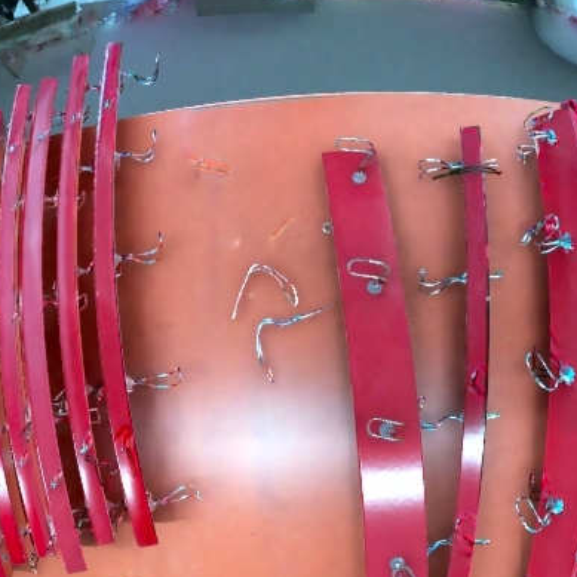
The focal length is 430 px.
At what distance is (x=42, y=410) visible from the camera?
257 mm

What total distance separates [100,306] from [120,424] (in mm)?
80

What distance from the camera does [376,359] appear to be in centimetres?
26.6

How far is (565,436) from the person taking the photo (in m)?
0.23

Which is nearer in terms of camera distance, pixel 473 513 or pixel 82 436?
pixel 473 513

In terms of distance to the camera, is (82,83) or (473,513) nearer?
(473,513)

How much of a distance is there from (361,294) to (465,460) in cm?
12.9

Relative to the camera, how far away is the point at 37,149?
296 millimetres

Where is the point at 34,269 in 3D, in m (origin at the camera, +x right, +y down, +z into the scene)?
(-0.189, -0.015, 0.278)

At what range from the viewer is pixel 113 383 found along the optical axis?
0.26 meters

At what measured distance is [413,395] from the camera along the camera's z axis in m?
0.26

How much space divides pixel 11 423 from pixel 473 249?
35.0 cm

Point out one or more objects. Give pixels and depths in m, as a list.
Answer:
- red bar [387,384]: 0.261 m

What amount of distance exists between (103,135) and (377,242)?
0.738 feet

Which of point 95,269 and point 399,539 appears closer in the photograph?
point 399,539

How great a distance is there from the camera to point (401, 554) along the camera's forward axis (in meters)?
0.23

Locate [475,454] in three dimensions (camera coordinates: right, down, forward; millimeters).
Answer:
(116, 104, 233)

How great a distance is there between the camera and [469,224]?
0.26 metres
